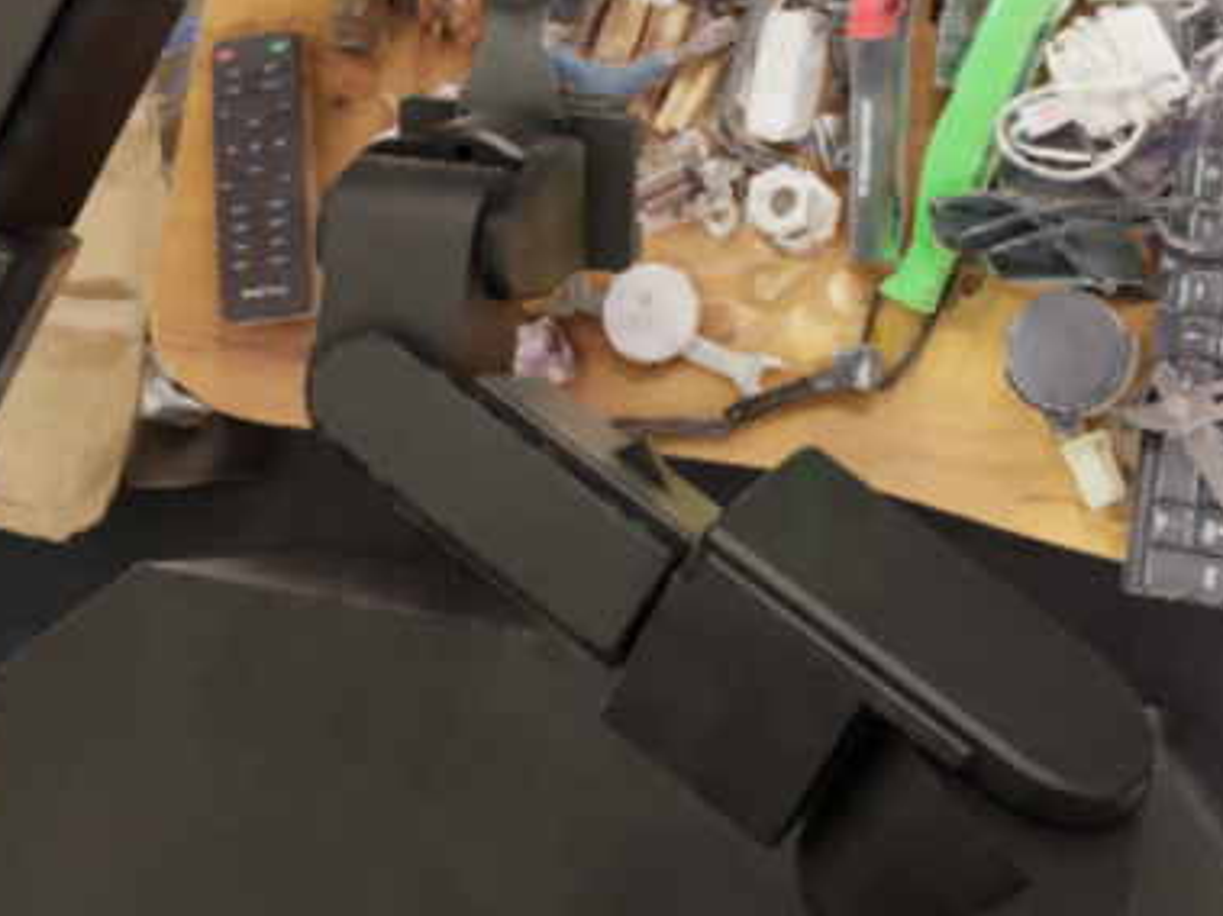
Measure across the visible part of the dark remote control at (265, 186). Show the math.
Real size ≈ 13.8 cm
Edge pixels: (259, 32), (272, 322)
Apparent size = √((272 - 259)² + (322 - 32)²) = 290 px
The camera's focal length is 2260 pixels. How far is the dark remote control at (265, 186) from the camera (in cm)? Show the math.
Distance = focal length · real size / apparent size = 2260 · 13.8 / 290 = 107.5 cm
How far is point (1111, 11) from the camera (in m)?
0.952
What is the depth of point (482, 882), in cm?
99.9
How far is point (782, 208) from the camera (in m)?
0.994
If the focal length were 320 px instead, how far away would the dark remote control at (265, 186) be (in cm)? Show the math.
Distance = focal length · real size / apparent size = 320 · 13.8 / 290 = 15.2 cm
